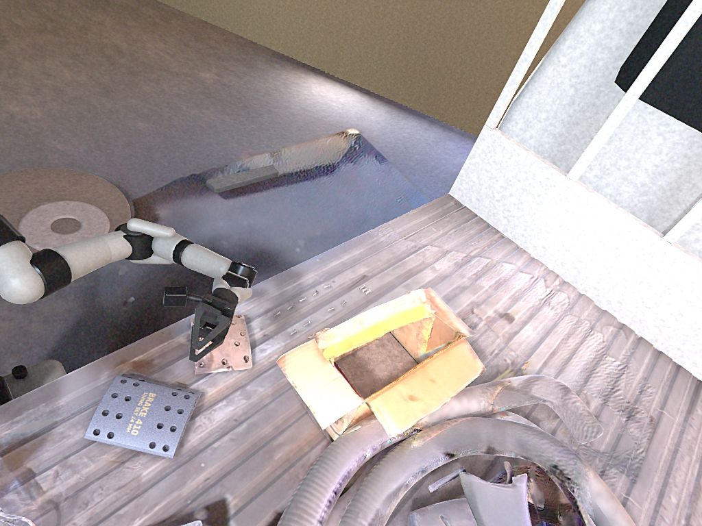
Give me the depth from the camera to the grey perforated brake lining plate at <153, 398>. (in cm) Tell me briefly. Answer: It's 106.5 cm away.
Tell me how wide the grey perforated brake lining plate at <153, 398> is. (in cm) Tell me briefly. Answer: I'd say 20.0 cm.
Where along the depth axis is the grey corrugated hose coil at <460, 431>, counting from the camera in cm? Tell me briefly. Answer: Depth: 109.9 cm.
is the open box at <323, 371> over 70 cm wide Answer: no
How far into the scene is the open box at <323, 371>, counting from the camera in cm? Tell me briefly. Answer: Around 103.1 cm.
